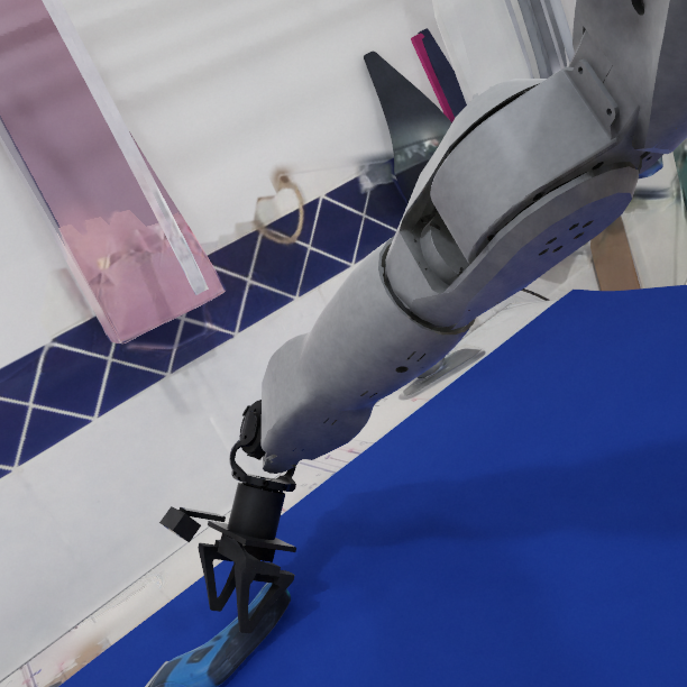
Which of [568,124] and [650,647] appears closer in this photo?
[568,124]

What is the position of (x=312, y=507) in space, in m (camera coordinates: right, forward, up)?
(-0.047, 0.995, -0.248)

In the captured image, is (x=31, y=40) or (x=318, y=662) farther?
(x=31, y=40)

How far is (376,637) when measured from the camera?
675 mm

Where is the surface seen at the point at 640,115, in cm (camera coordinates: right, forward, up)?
(15.2, 36.8, 11.6)

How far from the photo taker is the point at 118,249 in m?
0.911

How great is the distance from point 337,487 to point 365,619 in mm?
324

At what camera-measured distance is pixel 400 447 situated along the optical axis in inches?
41.62

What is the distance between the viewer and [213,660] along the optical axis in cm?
69.9

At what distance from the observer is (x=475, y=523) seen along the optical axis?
2.581 ft

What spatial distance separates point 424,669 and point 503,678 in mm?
78

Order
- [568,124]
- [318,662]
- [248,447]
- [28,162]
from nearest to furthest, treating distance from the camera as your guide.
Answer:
1. [568,124]
2. [318,662]
3. [248,447]
4. [28,162]

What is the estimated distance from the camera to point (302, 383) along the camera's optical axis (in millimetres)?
632

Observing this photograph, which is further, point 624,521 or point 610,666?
point 624,521

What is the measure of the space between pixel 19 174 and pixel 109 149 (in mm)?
134

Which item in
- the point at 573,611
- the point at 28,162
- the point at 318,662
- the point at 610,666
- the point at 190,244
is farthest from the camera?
the point at 190,244

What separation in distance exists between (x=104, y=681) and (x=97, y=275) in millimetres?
525

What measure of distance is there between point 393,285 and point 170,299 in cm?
50.6

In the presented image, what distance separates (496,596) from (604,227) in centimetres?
37.9

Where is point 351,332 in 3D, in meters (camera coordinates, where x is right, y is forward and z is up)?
(0.006, 0.549, 0.008)

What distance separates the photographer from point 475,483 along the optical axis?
86.8cm

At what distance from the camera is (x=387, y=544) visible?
0.822 meters

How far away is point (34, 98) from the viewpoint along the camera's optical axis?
0.881m
